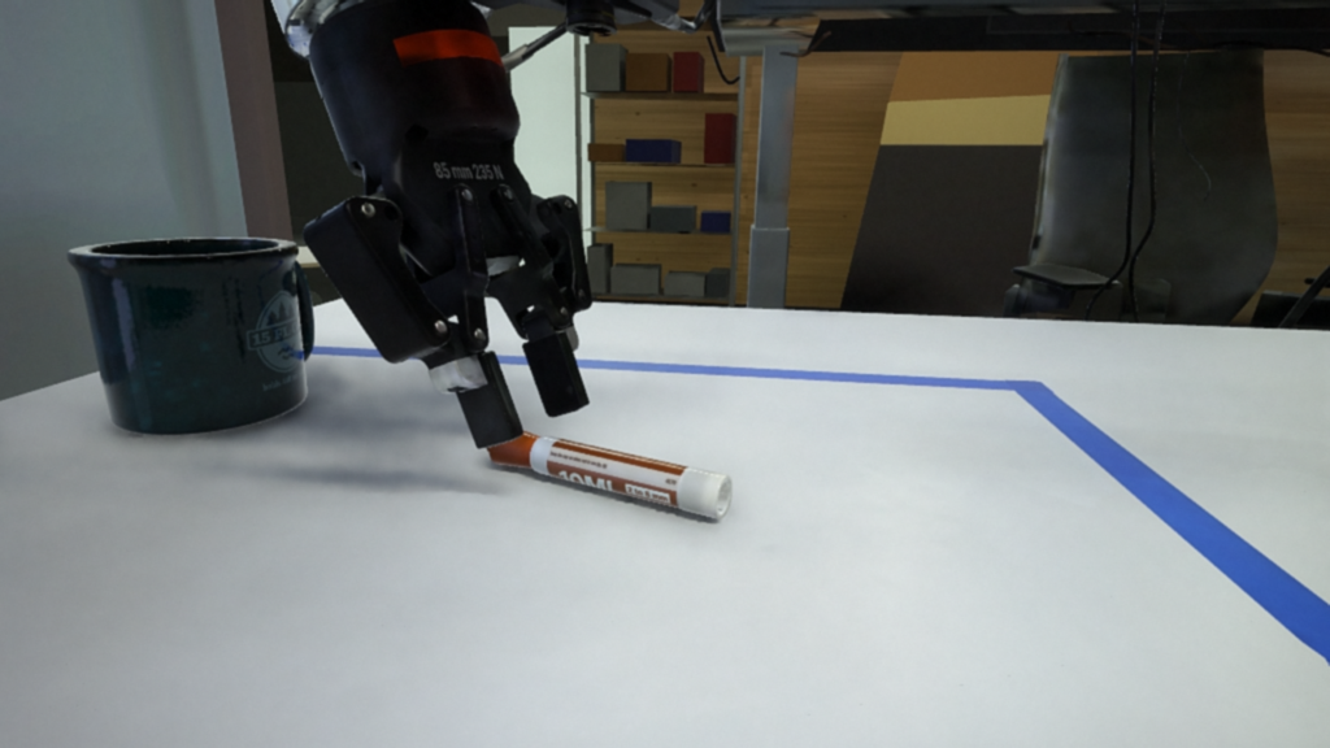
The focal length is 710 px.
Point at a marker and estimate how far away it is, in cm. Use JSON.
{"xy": [698, 492], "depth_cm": 28.2}
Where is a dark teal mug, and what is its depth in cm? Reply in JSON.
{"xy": [203, 362], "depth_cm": 35.7}
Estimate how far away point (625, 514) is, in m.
0.29
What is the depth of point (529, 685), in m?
0.19
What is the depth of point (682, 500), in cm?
28.5
